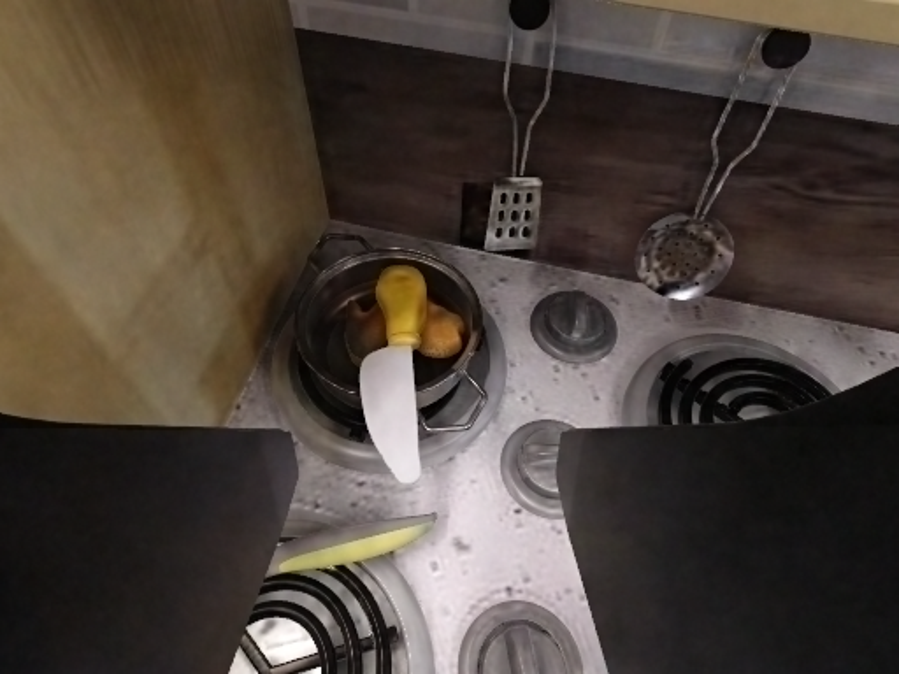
The width across the stove knob at pixel (582, 318) works out to 3.6 centimetres.
For the yellow-grey utensil at pixel (338, 546) versus the silver round skimmer, closer to the camera is the yellow-grey utensil.
The stove knob at pixel (582, 318) and the yellow-grey utensil at pixel (338, 546) are 18.4 centimetres apart.
From the lens, the silver slotted spatula at pixel (504, 241) is about 33.8 centimetres away.
